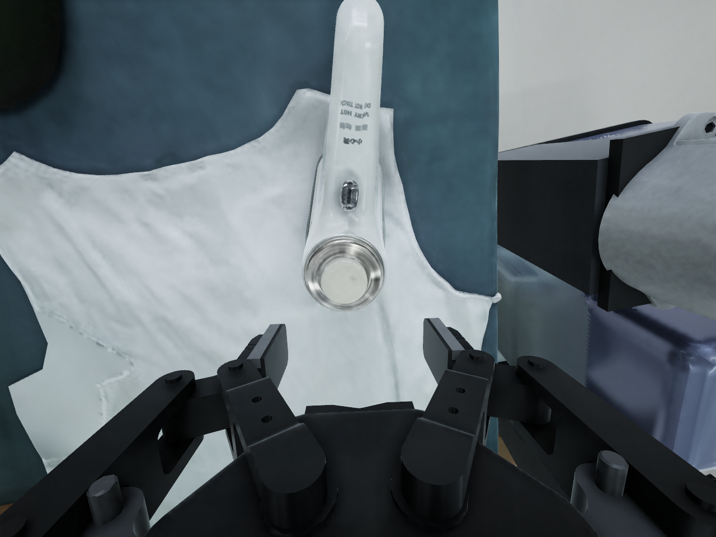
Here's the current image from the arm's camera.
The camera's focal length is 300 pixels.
1. nearer the camera? the spot at pixel <188, 207> or the spot at pixel <66, 428>
A: the spot at pixel <188, 207>
B: the spot at pixel <66, 428>
A
2. Please report the distance between the lens and the white handheld appliance seen at <354, 101>.
A: 0.36 m
B: 0.51 m
C: 0.17 m
D: 0.25 m
C
3. between the spot at pixel <9, 409> and the spot at pixel <460, 170> which is further from camera
A: the spot at pixel <460, 170>
B: the spot at pixel <9, 409>
B
4. Please tell me the depth of the spot at pixel <474, 433> as seen from the camera.
A: 0.04 m
B: 0.07 m
B
5. What's the camera depth reading for the spot at pixel <437, 235>?
A: 1.00 m
B: 0.54 m
C: 1.86 m
D: 0.29 m
D
6. Let me know the depth of the spot at pixel <711, 265>.
A: 0.21 m
B: 0.05 m
C: 0.10 m
A
